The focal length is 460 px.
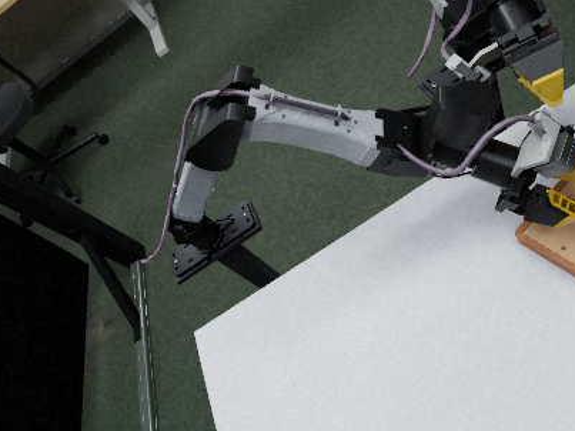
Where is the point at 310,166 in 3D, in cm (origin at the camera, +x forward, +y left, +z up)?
(171.3, -8.6, 19.0)

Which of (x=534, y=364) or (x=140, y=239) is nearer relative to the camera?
(x=534, y=364)

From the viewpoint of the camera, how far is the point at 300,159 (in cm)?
175.4

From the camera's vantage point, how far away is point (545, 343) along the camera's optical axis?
1.962 feet

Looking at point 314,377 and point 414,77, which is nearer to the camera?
point 314,377

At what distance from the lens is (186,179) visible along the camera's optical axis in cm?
69.9

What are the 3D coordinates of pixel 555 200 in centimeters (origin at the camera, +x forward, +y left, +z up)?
(56.5, -33.1, 2.0)

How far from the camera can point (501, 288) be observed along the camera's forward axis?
65.1 cm

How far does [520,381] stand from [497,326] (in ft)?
0.24

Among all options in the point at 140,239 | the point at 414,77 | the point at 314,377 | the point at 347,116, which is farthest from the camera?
the point at 140,239

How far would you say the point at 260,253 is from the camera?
5.384ft

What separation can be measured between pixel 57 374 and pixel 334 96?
1.40 metres

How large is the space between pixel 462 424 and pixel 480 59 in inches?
18.99

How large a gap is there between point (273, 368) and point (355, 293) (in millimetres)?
182

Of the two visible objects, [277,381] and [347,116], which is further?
[277,381]

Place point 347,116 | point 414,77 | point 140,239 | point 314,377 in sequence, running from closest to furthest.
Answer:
1. point 347,116
2. point 314,377
3. point 414,77
4. point 140,239

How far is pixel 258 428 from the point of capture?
728 millimetres

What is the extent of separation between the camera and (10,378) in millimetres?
1368

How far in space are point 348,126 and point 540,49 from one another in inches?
9.89

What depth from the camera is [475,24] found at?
710 mm

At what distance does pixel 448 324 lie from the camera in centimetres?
66.4

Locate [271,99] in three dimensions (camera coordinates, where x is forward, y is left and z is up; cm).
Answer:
(55.0, 1.9, 14.4)

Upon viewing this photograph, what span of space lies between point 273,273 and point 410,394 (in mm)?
516
